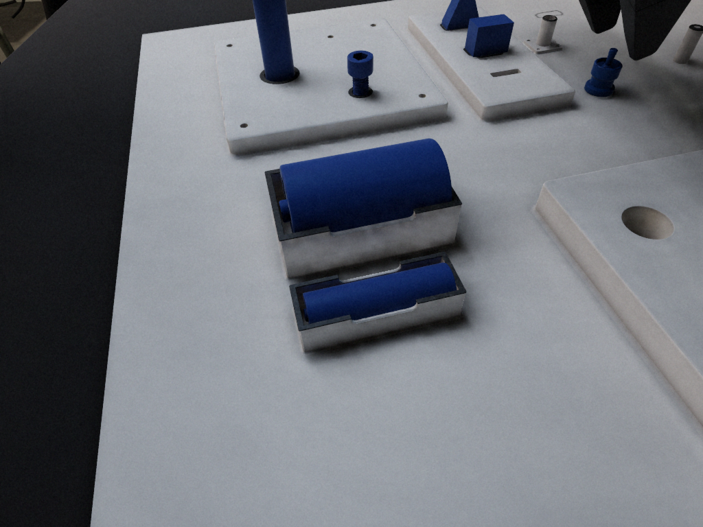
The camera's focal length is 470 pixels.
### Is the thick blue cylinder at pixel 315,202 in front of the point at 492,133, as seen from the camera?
yes

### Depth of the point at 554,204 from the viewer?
17.6 centimetres from the camera.

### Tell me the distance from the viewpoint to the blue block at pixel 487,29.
It's about 25.2 centimetres away.

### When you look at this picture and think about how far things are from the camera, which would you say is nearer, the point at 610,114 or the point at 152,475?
The nearer one is the point at 152,475.

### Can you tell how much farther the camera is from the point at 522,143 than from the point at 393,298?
Roughly 7.3 centimetres farther from the camera.

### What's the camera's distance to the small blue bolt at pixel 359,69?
About 22.5 centimetres.

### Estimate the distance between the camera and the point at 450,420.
13.5 centimetres or so.

